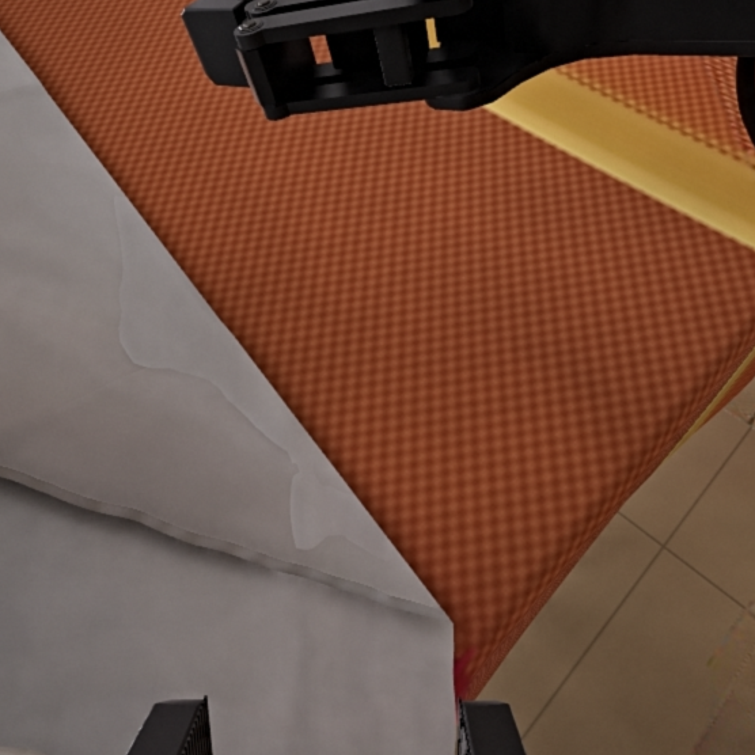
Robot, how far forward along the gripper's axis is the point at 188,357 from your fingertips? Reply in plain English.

Something like 0.144 m.

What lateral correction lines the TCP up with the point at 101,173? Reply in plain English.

Close to 0.123 m to the left.

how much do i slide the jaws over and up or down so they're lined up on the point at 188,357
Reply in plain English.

Go 0.066 m to the left and 0.046 m up.

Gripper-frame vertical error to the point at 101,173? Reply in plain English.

The TCP, moving up or down in the gripper's frame to center on the point at 101,173, needs to go 0.123 m up.

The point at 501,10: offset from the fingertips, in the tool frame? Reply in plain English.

In the end effector's own frame, reaching the point at 501,10 takes a move of 0.034 m to the right, 0.133 m up and 0.052 m forward.

